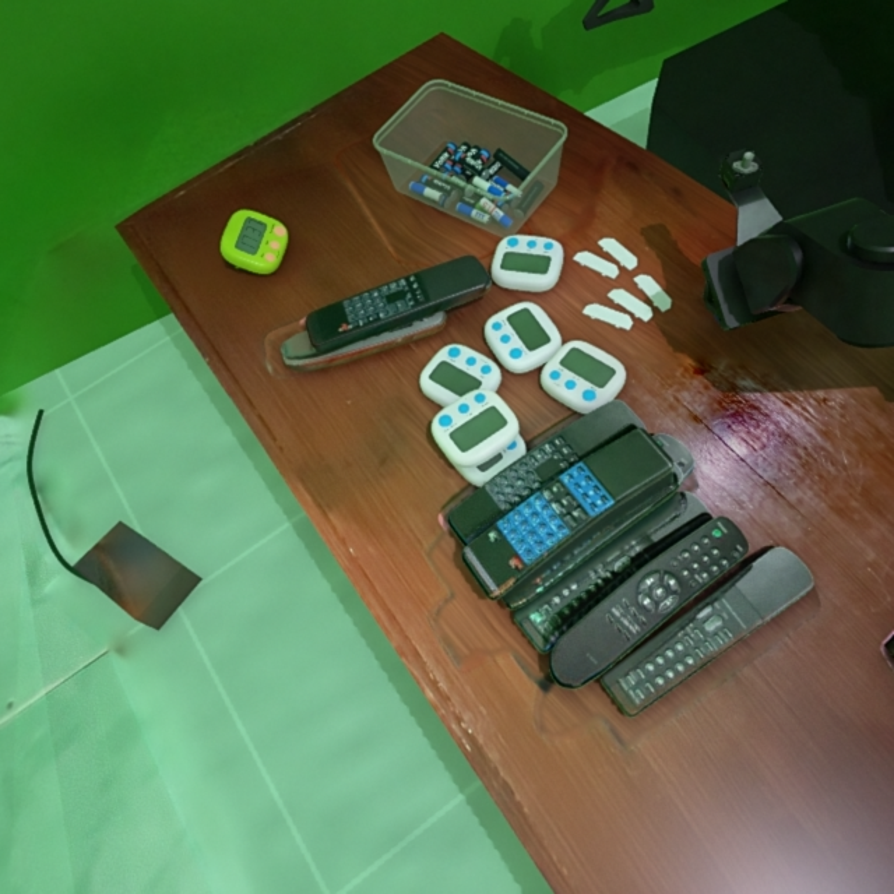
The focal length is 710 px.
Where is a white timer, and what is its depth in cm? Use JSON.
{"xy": [475, 421], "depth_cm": 66.8}
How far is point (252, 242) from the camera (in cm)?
82.5
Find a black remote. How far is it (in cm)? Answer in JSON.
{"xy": [626, 477], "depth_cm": 59.4}
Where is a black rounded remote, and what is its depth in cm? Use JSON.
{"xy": [598, 627], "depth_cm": 56.7}
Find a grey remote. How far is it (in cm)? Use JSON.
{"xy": [654, 680], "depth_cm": 56.1}
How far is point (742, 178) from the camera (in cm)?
59.2
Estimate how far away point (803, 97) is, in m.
0.952
